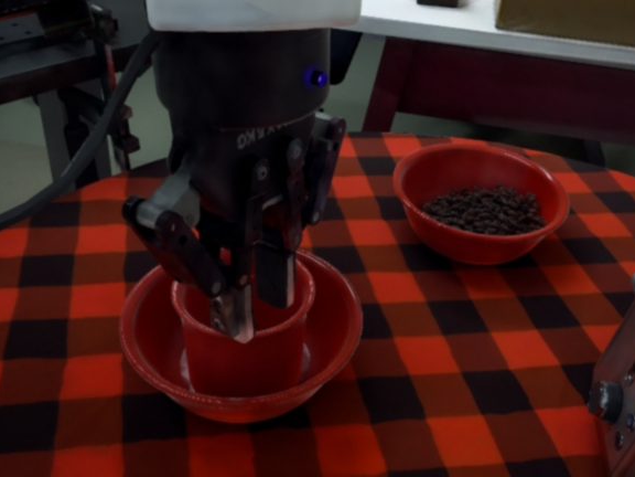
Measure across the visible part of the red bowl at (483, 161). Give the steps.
Physical size: about 15.5 cm
Opposite edges: (402, 203), (569, 203)
Size in the image = 569 - 402 = 167 px
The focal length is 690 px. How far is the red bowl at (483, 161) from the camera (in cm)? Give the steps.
Depth = focal length * physical size / size in the image = 690 * 15.5 / 167 = 64.0 cm
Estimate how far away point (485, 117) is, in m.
1.259
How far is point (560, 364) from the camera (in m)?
0.535
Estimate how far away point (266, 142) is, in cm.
31.2
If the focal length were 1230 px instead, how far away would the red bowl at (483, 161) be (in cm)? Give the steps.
Depth = focal length * physical size / size in the image = 1230 * 15.5 / 167 = 114.2 cm
